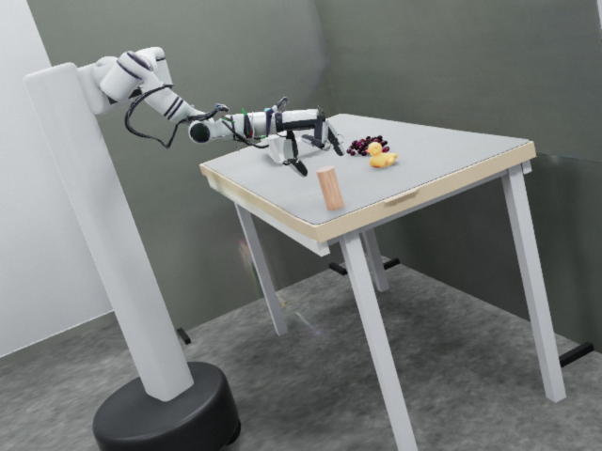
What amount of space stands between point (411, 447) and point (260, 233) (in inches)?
63.49

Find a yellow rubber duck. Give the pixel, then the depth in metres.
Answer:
[373,147], 2.048 metres

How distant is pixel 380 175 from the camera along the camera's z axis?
199.0 cm

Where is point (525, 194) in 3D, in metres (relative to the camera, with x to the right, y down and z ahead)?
(0.590, -0.083, 1.937)

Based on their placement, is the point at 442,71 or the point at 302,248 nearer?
the point at 442,71

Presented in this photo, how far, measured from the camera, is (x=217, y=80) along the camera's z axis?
3.201 m

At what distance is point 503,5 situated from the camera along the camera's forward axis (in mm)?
2091

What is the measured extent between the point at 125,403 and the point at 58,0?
5.244 ft

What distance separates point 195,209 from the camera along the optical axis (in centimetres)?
326.7

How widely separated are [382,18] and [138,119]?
3.614 feet

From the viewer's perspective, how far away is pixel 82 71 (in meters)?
2.065

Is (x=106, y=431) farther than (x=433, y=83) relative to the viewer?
No

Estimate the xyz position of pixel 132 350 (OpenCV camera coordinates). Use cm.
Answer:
(-53.5, 39.8, 233.5)

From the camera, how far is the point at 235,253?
3.378m

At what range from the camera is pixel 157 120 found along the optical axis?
313.2cm

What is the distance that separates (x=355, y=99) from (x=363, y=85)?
0.126 m

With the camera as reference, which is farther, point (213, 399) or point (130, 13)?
point (130, 13)

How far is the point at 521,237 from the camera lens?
196.2cm
